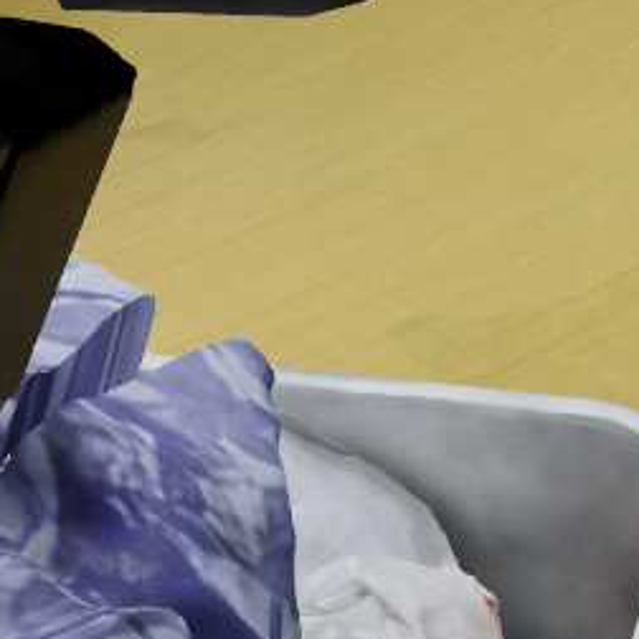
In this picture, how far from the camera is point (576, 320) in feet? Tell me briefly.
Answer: Depth: 3.8 ft.
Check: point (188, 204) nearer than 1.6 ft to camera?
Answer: No
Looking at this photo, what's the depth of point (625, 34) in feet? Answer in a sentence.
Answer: I'd estimate 4.1 ft.
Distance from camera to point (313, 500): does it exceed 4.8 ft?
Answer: No
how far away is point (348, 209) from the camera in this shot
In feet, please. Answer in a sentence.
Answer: The depth is 4.0 ft.
